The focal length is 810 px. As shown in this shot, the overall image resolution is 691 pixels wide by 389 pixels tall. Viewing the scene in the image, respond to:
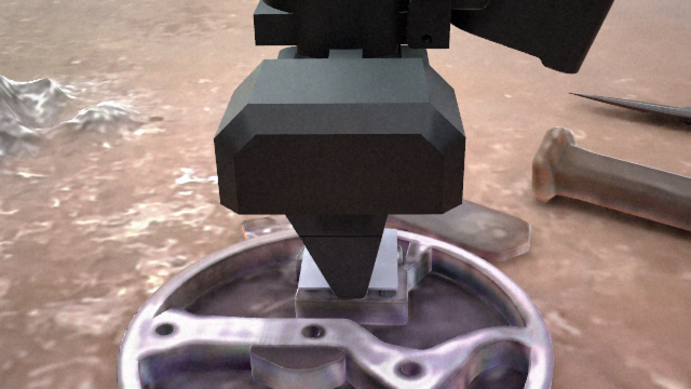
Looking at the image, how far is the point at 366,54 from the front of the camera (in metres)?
0.250

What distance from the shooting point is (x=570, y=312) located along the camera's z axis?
1.079ft

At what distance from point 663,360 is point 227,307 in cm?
16.7

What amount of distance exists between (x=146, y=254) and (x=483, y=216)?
159 mm

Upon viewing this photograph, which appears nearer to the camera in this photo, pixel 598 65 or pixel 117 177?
pixel 117 177

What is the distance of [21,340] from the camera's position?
0.318 m

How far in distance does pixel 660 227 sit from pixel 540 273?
76 millimetres

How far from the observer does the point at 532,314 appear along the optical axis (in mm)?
290

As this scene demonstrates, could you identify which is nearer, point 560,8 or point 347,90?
point 347,90

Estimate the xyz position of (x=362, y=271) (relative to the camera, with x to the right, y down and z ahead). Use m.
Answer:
(0.006, 0.027, 0.284)

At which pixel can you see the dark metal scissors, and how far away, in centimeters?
[676, 111], 48.7 centimeters

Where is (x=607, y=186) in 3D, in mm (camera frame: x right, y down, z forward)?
(126, -4, 389)

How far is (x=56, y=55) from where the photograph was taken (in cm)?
62.9

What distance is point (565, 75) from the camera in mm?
575

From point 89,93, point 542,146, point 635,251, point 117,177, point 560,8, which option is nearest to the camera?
point 560,8

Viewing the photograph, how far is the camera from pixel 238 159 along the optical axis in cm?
19.5

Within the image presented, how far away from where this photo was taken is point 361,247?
27.5 cm

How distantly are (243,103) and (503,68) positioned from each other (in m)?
0.419
